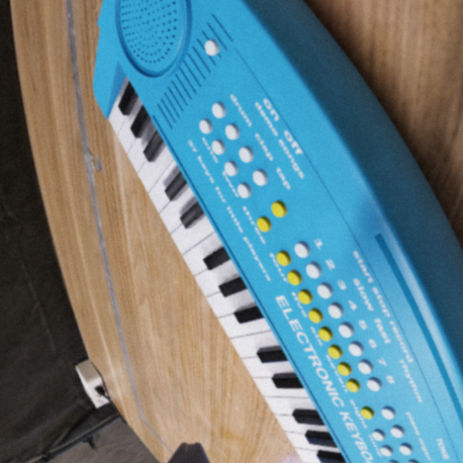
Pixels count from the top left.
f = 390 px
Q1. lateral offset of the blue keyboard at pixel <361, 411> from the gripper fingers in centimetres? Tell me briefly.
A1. Maybe 7.7 cm right.

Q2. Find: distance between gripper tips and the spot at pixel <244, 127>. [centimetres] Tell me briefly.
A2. My estimate: 12.1 cm.

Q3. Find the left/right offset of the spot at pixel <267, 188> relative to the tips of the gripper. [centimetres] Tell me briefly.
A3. Maybe 3.0 cm right.

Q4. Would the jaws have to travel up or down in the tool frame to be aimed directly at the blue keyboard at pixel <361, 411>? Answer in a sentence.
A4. Move the gripper down.

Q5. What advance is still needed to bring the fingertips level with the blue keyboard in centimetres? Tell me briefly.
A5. 4.0 cm forward.

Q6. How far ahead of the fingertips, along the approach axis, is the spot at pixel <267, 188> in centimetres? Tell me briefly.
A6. 8.6 cm along the approach axis.

